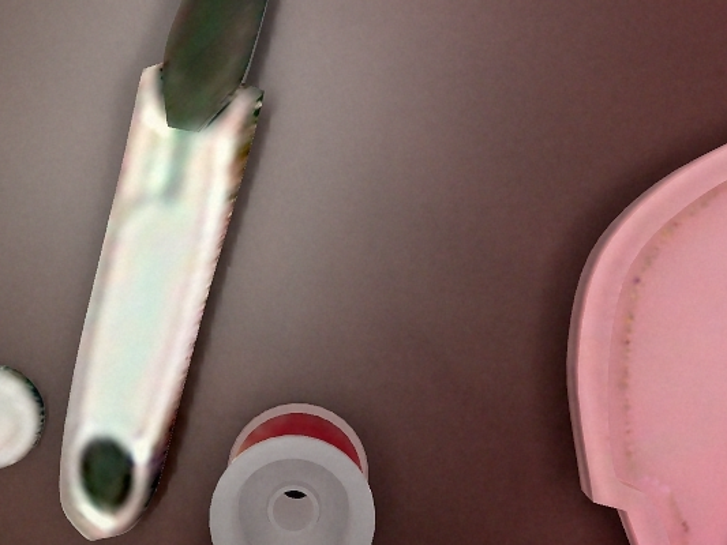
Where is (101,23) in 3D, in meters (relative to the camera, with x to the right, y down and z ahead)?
(-0.042, -0.040, 0.165)

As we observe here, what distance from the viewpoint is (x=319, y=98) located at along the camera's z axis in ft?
0.548

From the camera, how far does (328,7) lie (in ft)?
0.546

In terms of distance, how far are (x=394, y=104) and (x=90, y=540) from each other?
85 millimetres

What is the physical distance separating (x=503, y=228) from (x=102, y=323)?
2.59 inches

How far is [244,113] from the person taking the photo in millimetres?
157

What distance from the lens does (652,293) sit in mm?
168

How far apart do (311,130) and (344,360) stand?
38 mm

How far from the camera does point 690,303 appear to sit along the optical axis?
0.168m

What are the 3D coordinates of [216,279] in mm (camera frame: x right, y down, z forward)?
(-24, 1, 168)

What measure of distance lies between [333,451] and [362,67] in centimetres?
6.3

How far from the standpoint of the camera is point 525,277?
0.169 m

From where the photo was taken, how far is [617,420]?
6.63 inches

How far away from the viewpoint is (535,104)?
0.552ft

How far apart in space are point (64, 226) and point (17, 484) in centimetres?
4.3

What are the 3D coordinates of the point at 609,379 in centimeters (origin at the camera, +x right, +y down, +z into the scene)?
(4.0, 1.7, 16.8)

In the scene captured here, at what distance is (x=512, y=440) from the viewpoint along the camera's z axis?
170 mm

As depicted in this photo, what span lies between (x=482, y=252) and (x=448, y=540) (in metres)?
0.048
